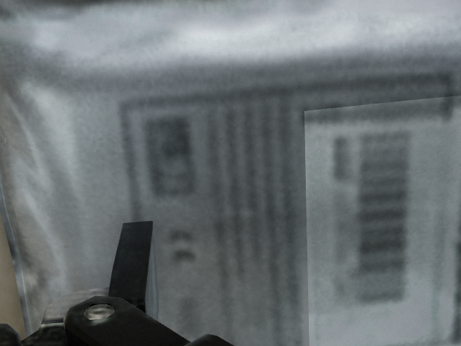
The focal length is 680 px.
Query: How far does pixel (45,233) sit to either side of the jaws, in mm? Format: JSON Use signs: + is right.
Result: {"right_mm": -73}
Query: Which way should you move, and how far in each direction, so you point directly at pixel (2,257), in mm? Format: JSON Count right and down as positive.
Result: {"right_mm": -88, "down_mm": 19}
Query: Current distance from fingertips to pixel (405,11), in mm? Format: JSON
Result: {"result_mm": 56}
